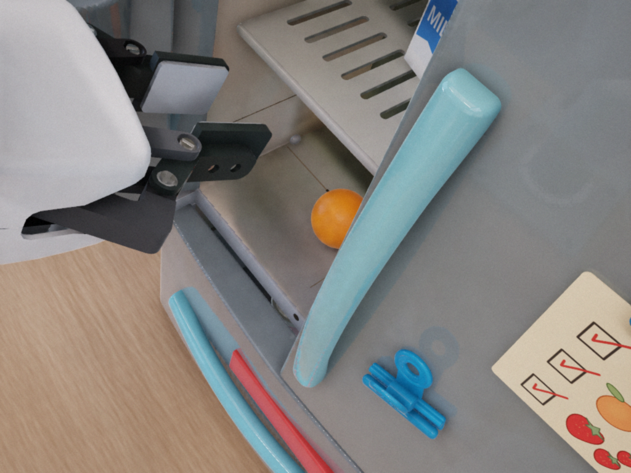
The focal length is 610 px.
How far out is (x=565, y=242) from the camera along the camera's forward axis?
0.672 ft

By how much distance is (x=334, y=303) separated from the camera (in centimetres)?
28.5

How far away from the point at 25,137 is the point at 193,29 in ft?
0.71

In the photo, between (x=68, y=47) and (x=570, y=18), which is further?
(x=68, y=47)

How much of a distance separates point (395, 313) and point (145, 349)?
1.409 feet

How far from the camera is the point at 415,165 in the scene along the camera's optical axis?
213mm

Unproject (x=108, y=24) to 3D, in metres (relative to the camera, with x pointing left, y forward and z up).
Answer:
(0.113, 0.331, 0.115)

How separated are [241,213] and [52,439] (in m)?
0.30

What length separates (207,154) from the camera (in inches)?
10.28

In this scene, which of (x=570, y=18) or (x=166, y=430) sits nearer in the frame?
(x=570, y=18)

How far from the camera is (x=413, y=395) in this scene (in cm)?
31.9

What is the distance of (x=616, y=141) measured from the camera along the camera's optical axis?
174 millimetres

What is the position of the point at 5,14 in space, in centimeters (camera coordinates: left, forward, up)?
(10.9, 21.5, 7.8)

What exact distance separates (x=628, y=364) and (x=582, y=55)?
0.11m

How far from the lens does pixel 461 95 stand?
0.19 metres

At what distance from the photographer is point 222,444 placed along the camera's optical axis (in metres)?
0.62

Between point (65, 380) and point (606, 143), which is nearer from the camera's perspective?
point (606, 143)
